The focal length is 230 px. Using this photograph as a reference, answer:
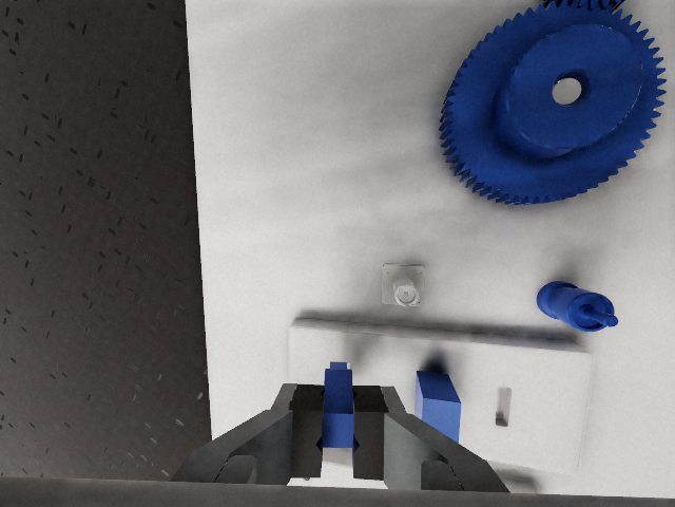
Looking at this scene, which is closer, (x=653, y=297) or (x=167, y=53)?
(x=653, y=297)

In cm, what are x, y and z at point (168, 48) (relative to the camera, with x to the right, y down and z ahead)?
(-8.3, -10.1, 11.3)

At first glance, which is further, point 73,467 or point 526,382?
point 73,467

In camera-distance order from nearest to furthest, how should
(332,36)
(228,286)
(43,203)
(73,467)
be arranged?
(332,36)
(228,286)
(43,203)
(73,467)

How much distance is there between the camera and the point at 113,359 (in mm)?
144

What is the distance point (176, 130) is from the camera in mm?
118

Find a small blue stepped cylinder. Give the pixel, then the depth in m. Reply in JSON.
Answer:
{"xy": [596, 318], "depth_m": 0.071}

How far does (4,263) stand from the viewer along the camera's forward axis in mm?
153

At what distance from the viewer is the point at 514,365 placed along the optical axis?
0.288ft

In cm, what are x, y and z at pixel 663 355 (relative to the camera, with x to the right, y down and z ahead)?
(12.1, 3.8, 8.5)

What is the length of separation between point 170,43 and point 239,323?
0.466 feet

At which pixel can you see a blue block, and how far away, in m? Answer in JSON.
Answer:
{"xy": [343, 436], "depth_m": 0.067}

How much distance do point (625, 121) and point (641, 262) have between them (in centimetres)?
5.0

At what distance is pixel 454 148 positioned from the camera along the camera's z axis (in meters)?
0.084

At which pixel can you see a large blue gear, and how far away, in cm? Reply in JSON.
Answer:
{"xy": [537, 156], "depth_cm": 7.6}

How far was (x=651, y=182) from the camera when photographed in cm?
8.0

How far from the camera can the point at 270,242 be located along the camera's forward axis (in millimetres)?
110

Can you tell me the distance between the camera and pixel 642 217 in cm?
8.2

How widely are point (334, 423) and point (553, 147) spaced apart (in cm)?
10.3

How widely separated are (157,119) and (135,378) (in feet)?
0.496
